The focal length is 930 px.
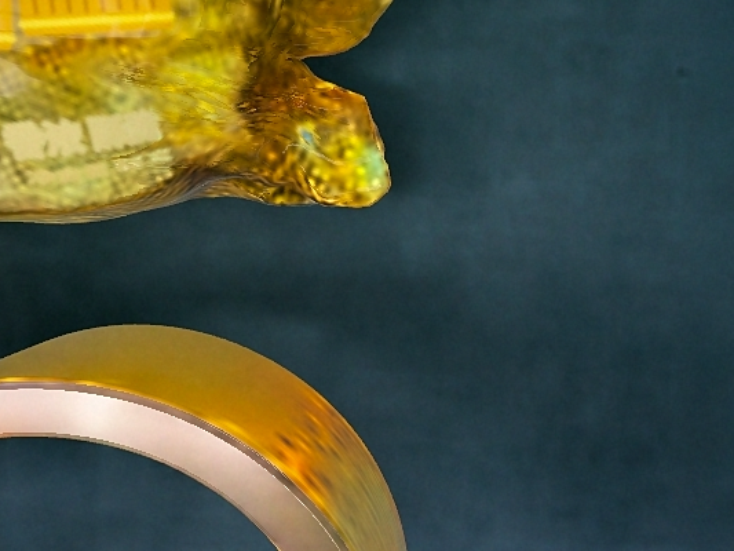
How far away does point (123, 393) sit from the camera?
0.109 m

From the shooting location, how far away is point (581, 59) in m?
0.195

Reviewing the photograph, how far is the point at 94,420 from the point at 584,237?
0.120m

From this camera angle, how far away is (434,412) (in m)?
0.199

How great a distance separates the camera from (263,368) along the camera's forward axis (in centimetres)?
15.1

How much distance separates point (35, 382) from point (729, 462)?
0.150 m

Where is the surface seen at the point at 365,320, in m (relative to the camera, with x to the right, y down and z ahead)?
(0.000, 0.010, 0.198)

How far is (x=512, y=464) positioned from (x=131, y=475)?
0.082m

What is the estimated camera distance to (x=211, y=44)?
5.93 inches

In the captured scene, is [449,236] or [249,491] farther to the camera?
[449,236]

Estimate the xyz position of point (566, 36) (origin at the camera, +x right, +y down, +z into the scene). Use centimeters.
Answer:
(4.2, -5.0, 19.4)

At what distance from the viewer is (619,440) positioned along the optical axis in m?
0.200

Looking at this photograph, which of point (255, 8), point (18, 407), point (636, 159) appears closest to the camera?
point (18, 407)

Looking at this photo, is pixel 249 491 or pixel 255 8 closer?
pixel 249 491

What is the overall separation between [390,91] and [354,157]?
0.030 m

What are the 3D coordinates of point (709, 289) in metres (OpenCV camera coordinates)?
(0.073, 0.003, 0.198)

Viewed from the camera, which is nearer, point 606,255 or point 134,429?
point 134,429

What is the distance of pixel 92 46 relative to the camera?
14.5 centimetres

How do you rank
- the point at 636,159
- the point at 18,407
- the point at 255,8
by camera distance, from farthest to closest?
the point at 636,159 → the point at 255,8 → the point at 18,407

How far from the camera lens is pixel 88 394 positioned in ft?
0.357

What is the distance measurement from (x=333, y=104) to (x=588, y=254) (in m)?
0.067

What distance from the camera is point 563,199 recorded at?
19.6 cm

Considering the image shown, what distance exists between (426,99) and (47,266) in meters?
0.088
